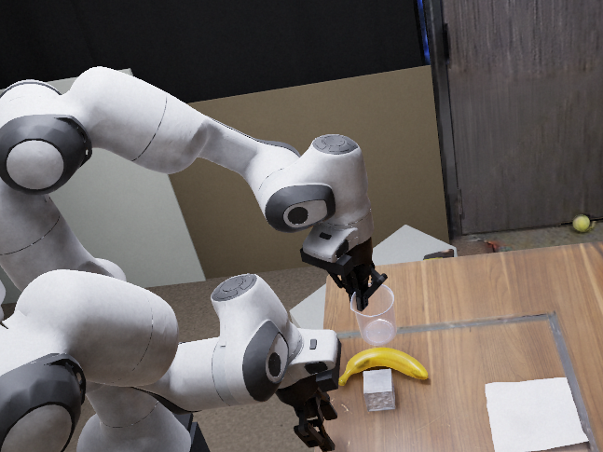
how far apart the clear measuring cup at (383, 315) and the yellow banana at (362, 362)
My estimate is 0.17 m.

please estimate depth for the yellow banana at (362, 362)
1.43 m.

Does the cube at (377, 396) fall at a range of less than 3 m from the camera?
yes

Compared with pixel (265, 120), is the clear measuring cup at (383, 315) closer to the camera?
yes

How far is the white tissue at (541, 418) from me, looking through this camera?
Roughly 1.27 m.

